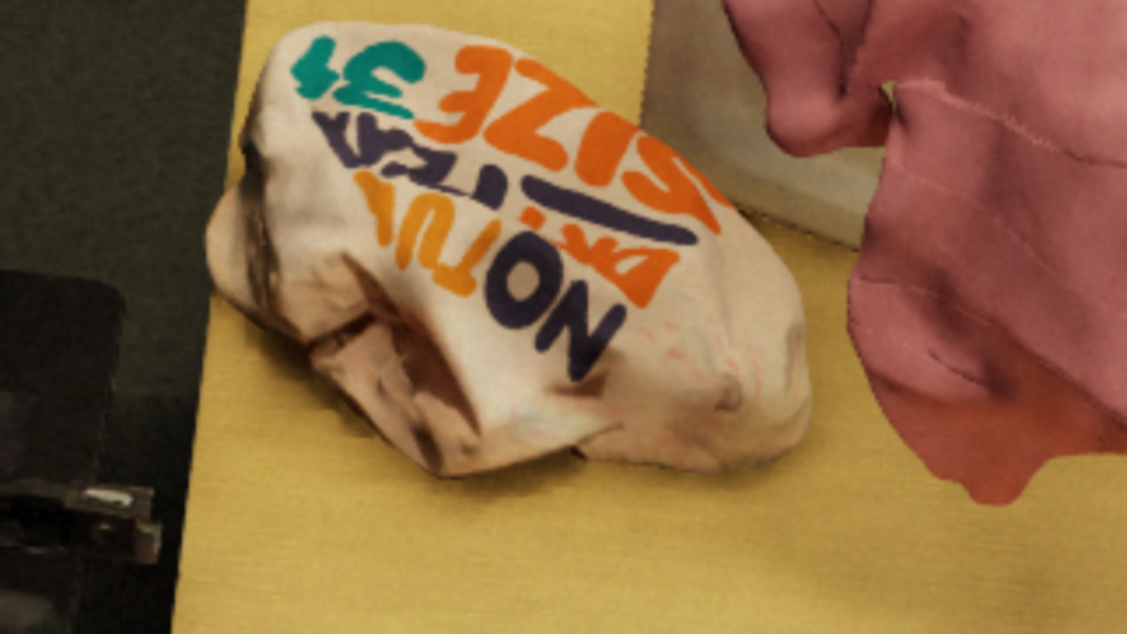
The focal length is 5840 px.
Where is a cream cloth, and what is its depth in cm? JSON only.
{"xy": [547, 239], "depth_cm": 238.6}
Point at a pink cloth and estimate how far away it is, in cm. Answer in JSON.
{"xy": [1125, 169], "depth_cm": 210.4}
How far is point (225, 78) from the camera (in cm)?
373.2
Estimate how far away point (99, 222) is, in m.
3.599
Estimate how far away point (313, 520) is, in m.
2.335
